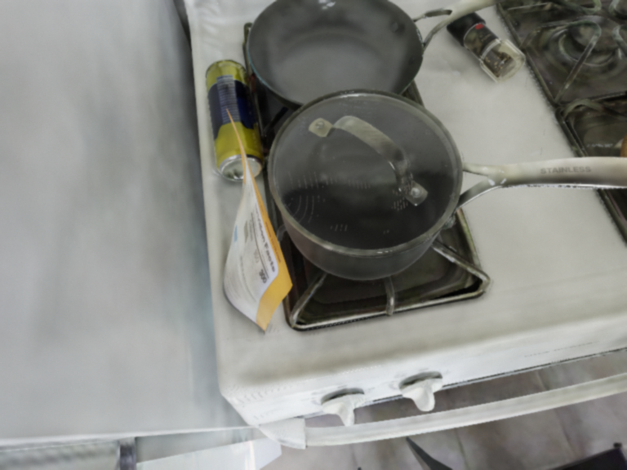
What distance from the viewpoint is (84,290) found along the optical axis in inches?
9.47

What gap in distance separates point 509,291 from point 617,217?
16.0 centimetres

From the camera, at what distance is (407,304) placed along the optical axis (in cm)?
43.0

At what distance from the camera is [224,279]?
41.3 centimetres

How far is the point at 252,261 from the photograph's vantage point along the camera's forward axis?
300mm

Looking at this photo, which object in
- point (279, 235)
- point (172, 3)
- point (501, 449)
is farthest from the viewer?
point (501, 449)

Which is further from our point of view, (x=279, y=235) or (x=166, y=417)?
(x=279, y=235)

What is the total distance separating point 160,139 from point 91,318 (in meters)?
0.270

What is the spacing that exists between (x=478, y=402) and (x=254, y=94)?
112.5cm

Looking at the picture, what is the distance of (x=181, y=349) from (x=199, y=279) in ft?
0.448

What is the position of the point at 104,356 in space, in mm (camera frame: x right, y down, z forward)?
(-128, 75, 250)

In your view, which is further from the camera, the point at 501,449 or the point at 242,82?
the point at 501,449

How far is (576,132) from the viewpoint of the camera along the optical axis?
0.537 meters

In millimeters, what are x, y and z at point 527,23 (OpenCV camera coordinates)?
(334, -331, 634)

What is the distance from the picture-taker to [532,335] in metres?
0.408

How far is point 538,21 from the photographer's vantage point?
2.085ft

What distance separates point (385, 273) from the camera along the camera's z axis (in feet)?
1.227
